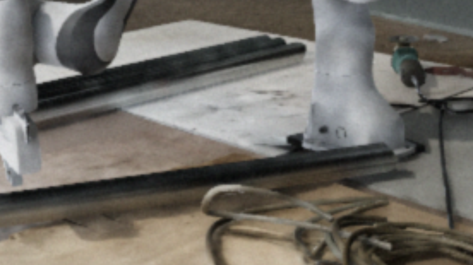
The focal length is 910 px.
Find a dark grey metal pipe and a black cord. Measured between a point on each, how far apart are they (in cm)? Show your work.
Dark grey metal pipe: pixel (88, 197), depth ≈ 142.4 cm
Black cord: pixel (436, 103), depth ≈ 201.0 cm
Offset in the image plane ≈ 75.4 cm
Depth offset = 201.0 − 142.4 = 58.6 cm
Distance = √(offset in the image plane² + depth offset²) = √(75.4² + 58.6²) = 95.5 cm
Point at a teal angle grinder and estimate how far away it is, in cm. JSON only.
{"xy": [410, 62], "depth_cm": 220.6}
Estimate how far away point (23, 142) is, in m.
1.289
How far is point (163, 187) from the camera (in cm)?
146.3
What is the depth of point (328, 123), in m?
1.731
